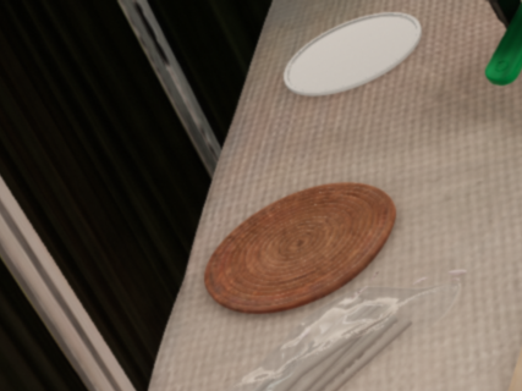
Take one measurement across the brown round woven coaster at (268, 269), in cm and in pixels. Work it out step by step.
True size ≈ 16.5 cm
Edge pixels: (209, 294), (393, 202)
Size in the image = √((393 - 209)² + (294 - 202)²) = 206 px
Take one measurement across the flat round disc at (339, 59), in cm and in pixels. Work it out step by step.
True size ≈ 14.5 cm
Edge pixels: (284, 83), (420, 25)
Size in the image = √((420 - 284)² + (83 - 25)²) = 148 px
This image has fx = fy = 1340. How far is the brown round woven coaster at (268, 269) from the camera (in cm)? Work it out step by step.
Depth = focal length · true size / size in the image = 1340 · 16.5 / 206 = 107.3 cm
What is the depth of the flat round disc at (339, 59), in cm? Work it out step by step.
Depth = focal length · true size / size in the image = 1340 · 14.5 / 148 = 131.3 cm
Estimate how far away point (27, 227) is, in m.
1.14
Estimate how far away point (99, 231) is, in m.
1.30
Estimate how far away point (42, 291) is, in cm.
113.9
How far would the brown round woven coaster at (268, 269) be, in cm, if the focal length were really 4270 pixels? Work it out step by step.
Depth = focal length · true size / size in the image = 4270 · 16.5 / 206 = 342.0 cm
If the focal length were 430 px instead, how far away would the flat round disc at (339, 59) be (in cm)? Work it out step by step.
Depth = focal length · true size / size in the image = 430 · 14.5 / 148 = 42.1 cm
